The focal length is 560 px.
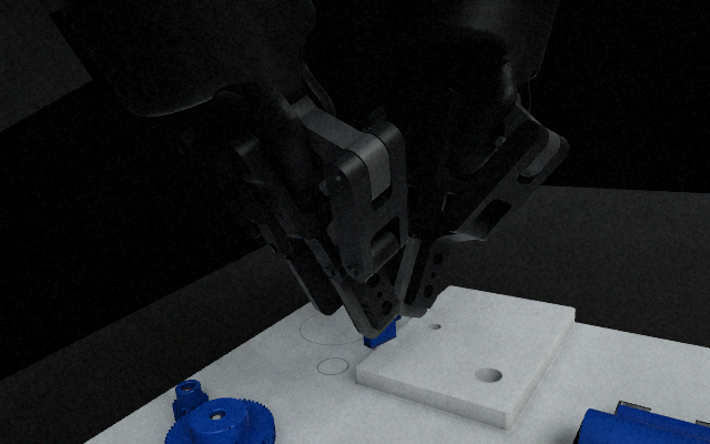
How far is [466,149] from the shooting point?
10.07 inches

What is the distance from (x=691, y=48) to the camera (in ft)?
4.034

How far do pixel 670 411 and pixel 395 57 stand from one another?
1373 millimetres

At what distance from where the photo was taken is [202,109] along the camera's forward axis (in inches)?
8.46

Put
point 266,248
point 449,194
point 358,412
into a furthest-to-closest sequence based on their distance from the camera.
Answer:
1. point 266,248
2. point 358,412
3. point 449,194

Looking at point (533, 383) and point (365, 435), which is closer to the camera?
point (365, 435)

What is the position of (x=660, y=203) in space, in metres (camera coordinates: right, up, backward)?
(0.406, 0.024, -0.748)

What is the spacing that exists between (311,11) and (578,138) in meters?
1.344

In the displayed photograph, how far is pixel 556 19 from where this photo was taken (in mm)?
1347

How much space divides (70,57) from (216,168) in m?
0.090

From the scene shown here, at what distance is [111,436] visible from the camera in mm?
343

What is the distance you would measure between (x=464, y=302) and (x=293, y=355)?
0.470ft

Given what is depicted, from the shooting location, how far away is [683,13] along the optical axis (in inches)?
48.03

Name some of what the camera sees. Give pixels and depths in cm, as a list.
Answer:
- small blue gear (193, 399): 34.8 cm

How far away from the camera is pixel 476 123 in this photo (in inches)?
9.88

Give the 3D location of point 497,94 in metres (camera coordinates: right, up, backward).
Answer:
(0.062, 0.055, -0.245)

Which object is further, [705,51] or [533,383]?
[705,51]

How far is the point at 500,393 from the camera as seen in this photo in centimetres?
33.4
